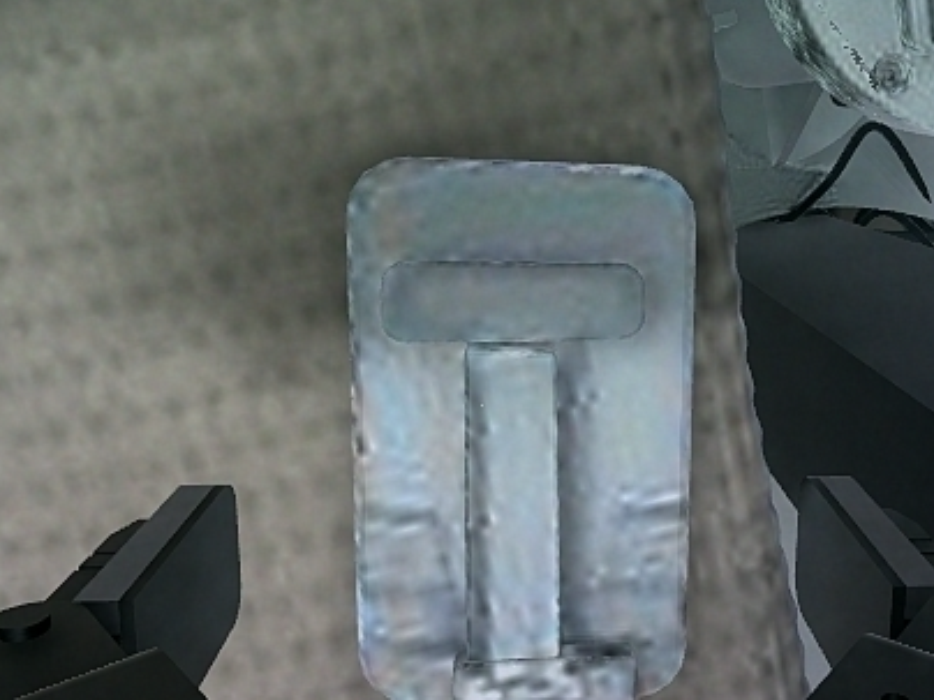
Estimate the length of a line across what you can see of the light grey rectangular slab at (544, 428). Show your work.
Physical size ~ 6.6 cm
Endpoints: (351, 428), (691, 428)
Size in pixels = 691 - 351 = 340 px
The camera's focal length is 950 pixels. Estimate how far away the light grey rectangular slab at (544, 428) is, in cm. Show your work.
Depth = focal length * physical size / size in pixels = 950 * 6.6 / 340 = 18.4 cm
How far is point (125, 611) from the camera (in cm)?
10.5
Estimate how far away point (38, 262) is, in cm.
18.5
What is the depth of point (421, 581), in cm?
19.1
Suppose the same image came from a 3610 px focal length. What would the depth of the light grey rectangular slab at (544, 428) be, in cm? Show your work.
Depth = focal length * physical size / size in pixels = 3610 * 6.6 / 340 = 70.1 cm
